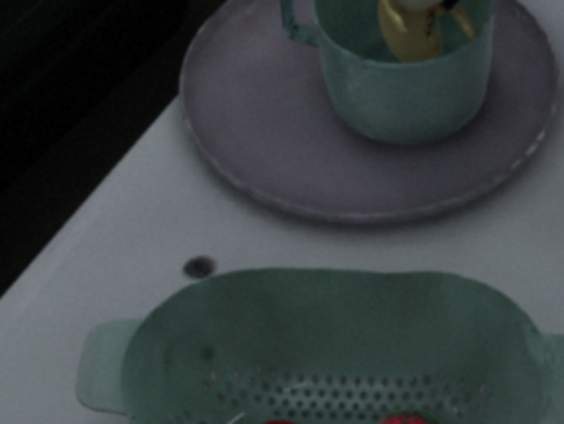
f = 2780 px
camera range to point [350, 46]: 2.0 metres
range point [343, 44] to the green colander at pixel [473, 319]: 0.3 metres
viewer distance to point [503, 307]: 1.7 metres
